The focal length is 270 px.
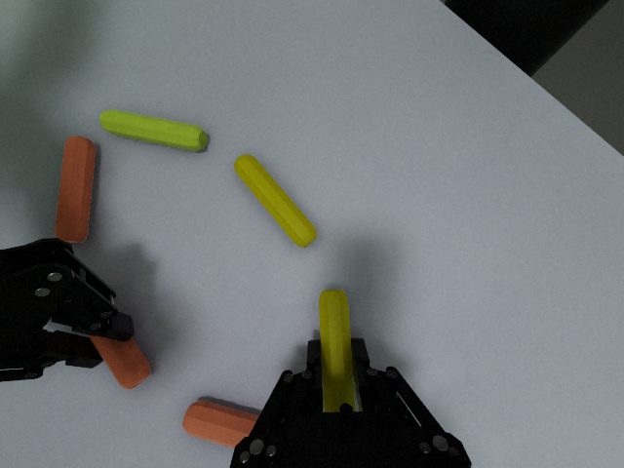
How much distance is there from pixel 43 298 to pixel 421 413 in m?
0.19

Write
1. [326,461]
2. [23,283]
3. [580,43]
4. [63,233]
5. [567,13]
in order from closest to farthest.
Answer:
[326,461]
[23,283]
[63,233]
[567,13]
[580,43]

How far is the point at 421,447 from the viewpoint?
10.4 centimetres

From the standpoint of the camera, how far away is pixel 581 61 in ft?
3.36

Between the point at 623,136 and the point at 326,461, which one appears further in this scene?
the point at 623,136

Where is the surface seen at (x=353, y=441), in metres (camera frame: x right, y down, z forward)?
(0.017, 0.083, 0.108)

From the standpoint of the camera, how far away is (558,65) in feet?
3.36

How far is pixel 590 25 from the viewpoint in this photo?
1047 mm

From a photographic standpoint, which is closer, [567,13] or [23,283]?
[23,283]

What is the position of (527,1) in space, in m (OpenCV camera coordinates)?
(0.173, -0.186, 0.214)

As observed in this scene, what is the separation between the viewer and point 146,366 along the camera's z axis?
0.608ft

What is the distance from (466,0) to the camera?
248 millimetres

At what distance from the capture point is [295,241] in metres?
0.19

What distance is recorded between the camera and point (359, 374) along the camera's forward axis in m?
0.14

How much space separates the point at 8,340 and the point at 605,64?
5.556ft

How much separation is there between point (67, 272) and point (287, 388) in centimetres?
12.6

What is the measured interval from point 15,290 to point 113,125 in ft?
0.46
